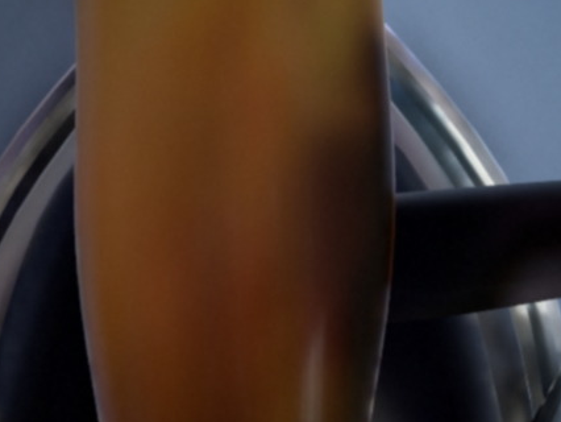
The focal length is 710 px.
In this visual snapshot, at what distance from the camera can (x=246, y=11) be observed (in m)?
0.062

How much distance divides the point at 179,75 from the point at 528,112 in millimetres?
129

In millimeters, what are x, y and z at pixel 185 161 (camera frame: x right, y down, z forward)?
(-8, -4, 61)

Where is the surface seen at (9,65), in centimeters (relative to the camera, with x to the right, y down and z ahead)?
(-6.4, -3.4, 16.4)

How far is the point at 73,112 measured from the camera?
159 mm

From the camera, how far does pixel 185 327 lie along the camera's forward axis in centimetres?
6.0

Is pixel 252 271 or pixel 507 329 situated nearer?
pixel 252 271

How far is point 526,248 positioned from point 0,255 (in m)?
0.104

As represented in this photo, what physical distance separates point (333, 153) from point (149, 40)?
19mm

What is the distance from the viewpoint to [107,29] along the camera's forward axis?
0.067 m

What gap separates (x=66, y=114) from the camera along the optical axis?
0.514ft

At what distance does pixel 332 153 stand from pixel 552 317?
4.47 inches

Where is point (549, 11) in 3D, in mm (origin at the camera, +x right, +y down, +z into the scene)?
(61, -46, 172)

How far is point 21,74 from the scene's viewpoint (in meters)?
0.164

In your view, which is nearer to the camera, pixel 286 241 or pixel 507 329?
pixel 286 241

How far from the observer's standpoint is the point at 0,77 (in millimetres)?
164

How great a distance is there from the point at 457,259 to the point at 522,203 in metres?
0.012

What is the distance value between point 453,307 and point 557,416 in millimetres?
93

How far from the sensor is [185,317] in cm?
6.0

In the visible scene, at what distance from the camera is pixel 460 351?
0.122 m
